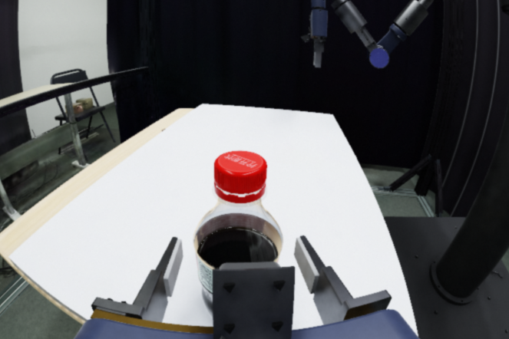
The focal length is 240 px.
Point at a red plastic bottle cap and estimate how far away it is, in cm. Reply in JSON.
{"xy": [245, 180], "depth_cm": 11.8}
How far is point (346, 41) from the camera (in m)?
1.397
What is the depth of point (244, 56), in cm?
144.3
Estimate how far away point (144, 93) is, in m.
1.632
